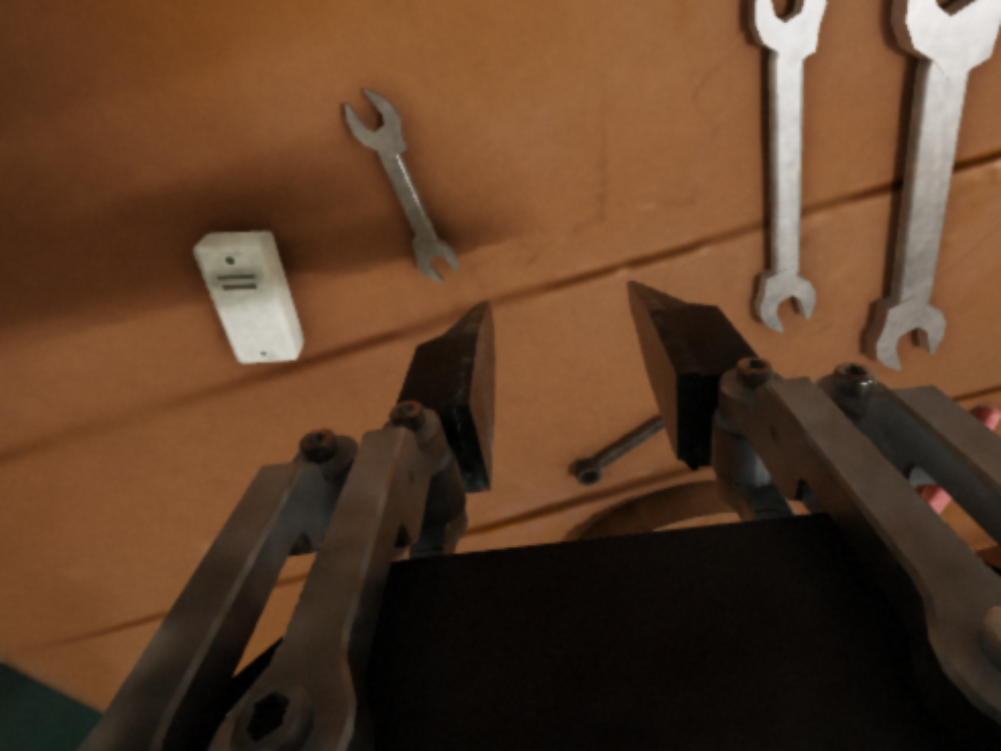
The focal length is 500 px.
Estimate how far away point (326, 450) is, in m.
0.073
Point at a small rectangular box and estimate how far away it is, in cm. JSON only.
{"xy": [271, 332], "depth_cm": 18.1}
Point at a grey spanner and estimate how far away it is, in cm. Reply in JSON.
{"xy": [918, 237], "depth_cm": 20.0}
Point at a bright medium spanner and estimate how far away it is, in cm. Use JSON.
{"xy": [786, 161], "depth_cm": 17.7}
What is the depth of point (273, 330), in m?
0.180
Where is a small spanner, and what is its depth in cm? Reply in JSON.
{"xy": [381, 139], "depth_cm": 15.8}
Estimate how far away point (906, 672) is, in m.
0.040
